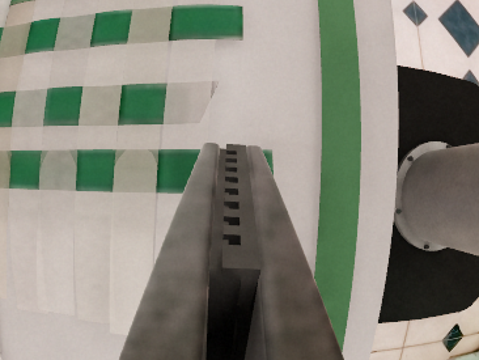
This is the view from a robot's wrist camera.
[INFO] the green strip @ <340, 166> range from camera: 0.127 m
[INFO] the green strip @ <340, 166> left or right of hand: right
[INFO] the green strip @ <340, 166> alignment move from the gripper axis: right 0.045 m / down 0.016 m
